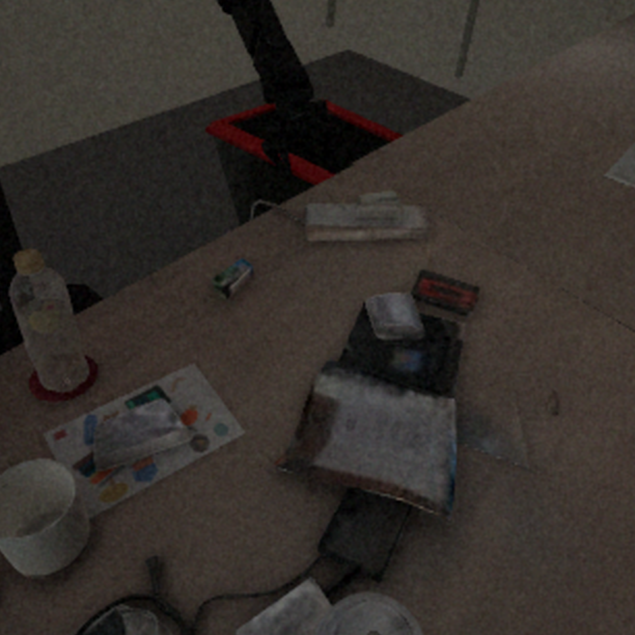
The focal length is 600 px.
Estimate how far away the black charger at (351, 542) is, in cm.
70.7
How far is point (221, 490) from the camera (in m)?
0.75
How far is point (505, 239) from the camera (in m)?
1.26
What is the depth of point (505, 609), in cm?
69.0
